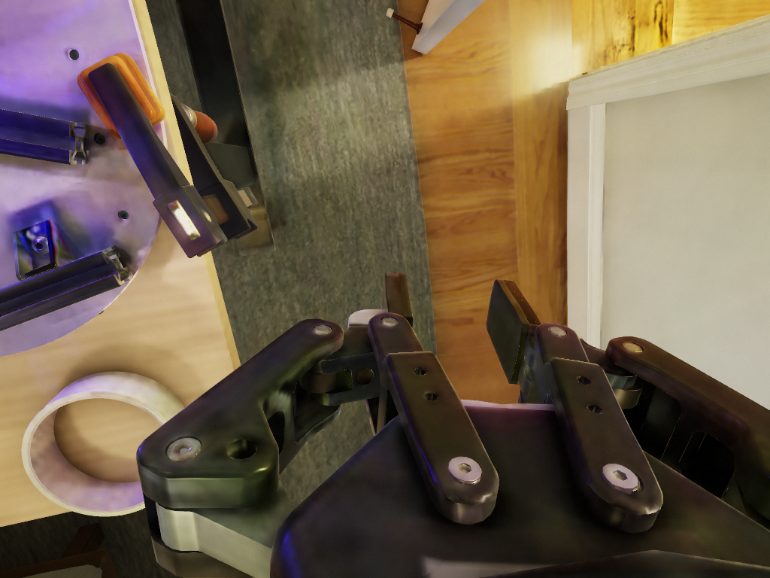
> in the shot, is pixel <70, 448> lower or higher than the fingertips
lower
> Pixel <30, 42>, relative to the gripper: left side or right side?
left
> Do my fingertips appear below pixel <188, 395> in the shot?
no
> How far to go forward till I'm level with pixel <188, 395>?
approx. 0.083 m
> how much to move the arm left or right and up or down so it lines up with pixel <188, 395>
left 0.148 m; down 0.103 m
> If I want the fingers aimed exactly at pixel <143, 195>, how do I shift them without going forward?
left 0.154 m; up 0.023 m
